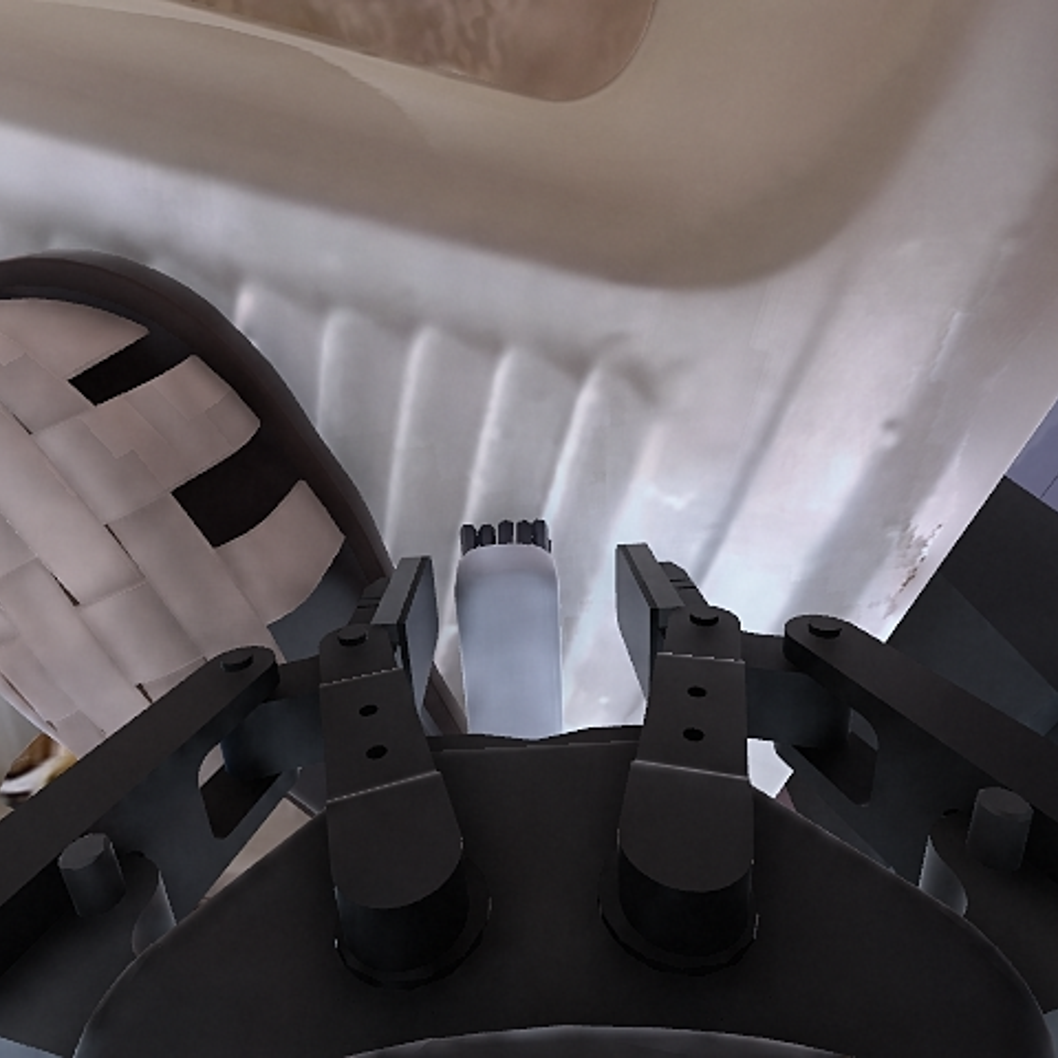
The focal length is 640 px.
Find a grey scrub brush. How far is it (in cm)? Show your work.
Position in the image: (525, 699)
Edges: (458, 632), (559, 627)
Span in pixels = √((559 - 458)² + (632 - 627)²) = 101 px
Actual span ≈ 2.5 cm
Depth = focal length × actual span / span in pixels = 640 × 2.5 / 101 = 15.8 cm
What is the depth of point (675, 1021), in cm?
5.2
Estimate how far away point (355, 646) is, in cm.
11.1
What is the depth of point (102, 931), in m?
0.070
